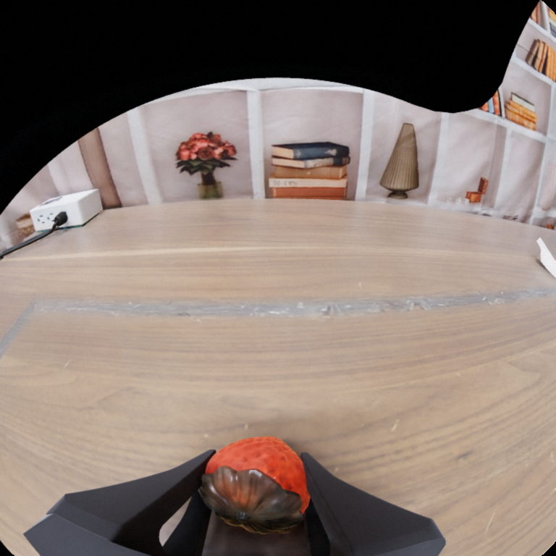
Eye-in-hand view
Given 60 cm, is the point at <177, 192> nearer the camera than that? (yes/no)

yes

Could you estimate how far the white masking tape at <545, 260> is from the camera? Measure in centimetres. Number only.

26.7

Give the depth of the red strawberry at <240, 476> relative to the camera. Measure in centimetres. Number only.

6.9

I'd like the distance from the camera to the point at <22, 318>. Measure in centimetres. Number only.

17.6

From the camera, how far is the white power strip box at <68, 209>? Measure in centimetres. Number only.

33.2

